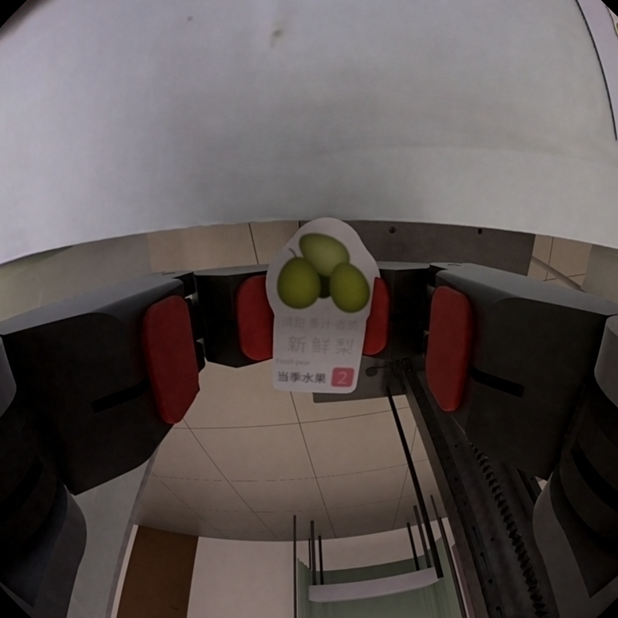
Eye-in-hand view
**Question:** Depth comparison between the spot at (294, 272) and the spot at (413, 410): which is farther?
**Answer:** The spot at (413, 410).

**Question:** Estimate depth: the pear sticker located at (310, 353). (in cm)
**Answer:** About 11.9 cm.

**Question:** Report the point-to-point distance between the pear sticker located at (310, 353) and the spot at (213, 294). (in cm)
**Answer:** About 4.6 cm.

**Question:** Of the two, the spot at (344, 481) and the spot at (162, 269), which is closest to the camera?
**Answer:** The spot at (162, 269).

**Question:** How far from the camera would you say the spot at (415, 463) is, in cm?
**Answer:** About 160.5 cm.

